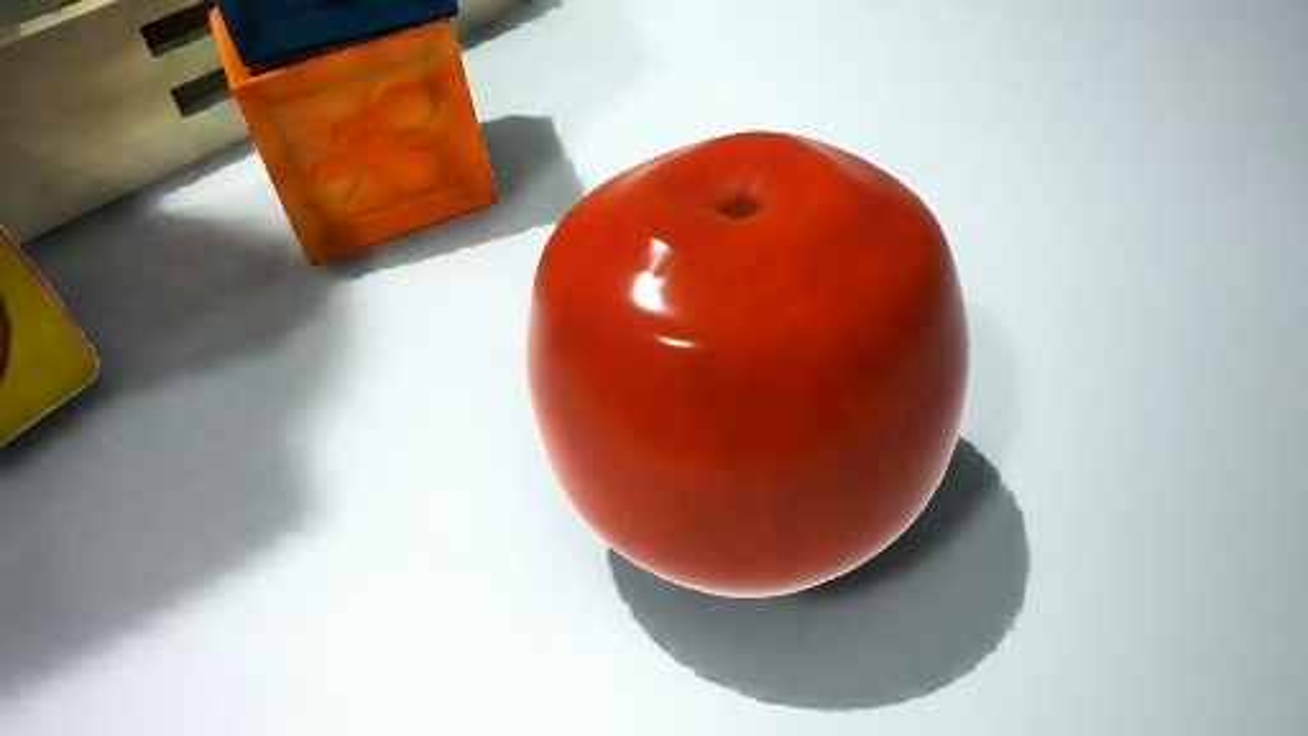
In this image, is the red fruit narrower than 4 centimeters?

nope

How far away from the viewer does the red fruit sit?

13.7 centimeters

